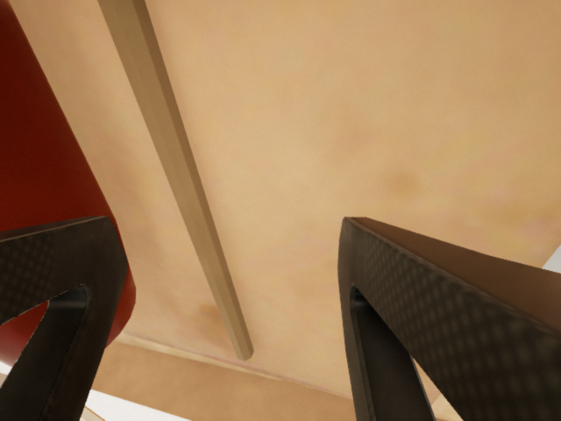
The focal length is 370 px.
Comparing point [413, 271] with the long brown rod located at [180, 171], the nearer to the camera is point [413, 271].
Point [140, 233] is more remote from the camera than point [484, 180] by 57 millimeters.
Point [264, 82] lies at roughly 81 millimeters from the camera.
